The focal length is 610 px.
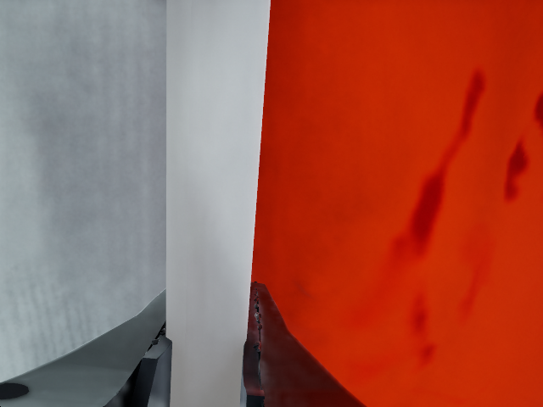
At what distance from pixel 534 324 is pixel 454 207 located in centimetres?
7.6

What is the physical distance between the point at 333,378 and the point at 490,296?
0.12m

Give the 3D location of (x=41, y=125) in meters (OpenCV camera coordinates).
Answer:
(-0.072, -0.024, 0.190)

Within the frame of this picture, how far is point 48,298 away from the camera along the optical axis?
0.22 m

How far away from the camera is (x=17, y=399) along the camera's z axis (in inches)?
2.59

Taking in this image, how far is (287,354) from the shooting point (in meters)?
0.10

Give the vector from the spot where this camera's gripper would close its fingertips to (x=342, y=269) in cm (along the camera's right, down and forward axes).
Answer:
(3.0, 0.1, 2.3)

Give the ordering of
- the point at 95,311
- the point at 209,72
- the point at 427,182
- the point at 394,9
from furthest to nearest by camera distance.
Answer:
the point at 95,311 > the point at 427,182 > the point at 394,9 > the point at 209,72

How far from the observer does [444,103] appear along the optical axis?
0.15 metres

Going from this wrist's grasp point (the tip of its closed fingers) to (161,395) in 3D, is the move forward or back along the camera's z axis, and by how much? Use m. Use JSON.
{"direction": "back", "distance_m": 0.047}

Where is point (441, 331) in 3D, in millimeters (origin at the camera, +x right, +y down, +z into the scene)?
(52, 39, 187)

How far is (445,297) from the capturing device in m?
0.18

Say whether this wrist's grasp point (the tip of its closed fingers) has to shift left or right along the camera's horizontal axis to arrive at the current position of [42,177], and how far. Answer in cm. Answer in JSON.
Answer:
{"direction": "left", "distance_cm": 6.3}

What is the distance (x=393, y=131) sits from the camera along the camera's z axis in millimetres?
148

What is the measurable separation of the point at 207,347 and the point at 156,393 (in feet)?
0.04

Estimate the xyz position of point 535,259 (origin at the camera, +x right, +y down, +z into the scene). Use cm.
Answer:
(8.6, 1.8, 19.9)

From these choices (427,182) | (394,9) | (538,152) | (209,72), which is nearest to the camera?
(209,72)

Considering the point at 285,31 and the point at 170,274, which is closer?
the point at 170,274

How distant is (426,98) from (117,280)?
13.3 centimetres

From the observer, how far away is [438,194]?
0.16m

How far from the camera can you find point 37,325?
0.721ft

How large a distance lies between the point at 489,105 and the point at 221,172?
10.3cm

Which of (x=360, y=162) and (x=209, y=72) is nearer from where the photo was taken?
(x=209, y=72)

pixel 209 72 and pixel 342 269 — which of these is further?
pixel 342 269

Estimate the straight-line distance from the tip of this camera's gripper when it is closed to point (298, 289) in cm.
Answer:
3.8

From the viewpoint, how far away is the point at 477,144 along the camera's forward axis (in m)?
0.16

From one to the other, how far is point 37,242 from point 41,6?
78mm
